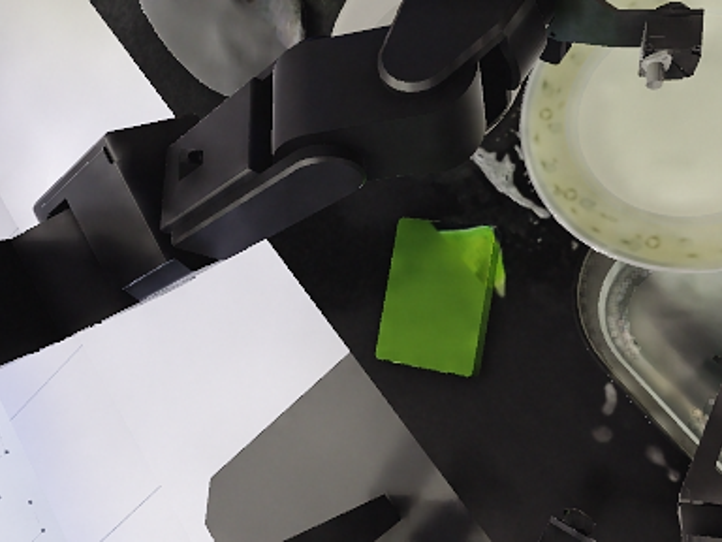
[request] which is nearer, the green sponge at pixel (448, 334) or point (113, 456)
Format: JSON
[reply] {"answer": "green sponge at pixel (448, 334)"}
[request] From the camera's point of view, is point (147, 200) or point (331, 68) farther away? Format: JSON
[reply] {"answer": "point (147, 200)"}
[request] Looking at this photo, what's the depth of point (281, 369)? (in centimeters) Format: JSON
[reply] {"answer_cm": 152}
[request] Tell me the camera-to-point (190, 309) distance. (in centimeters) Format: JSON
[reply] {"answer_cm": 165}
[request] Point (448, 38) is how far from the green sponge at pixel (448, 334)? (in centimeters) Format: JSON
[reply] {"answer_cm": 23}
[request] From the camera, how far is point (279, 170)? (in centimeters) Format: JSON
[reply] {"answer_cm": 34}
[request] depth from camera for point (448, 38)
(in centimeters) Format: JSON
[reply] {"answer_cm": 31}
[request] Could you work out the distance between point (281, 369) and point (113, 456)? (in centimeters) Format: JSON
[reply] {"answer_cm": 54}
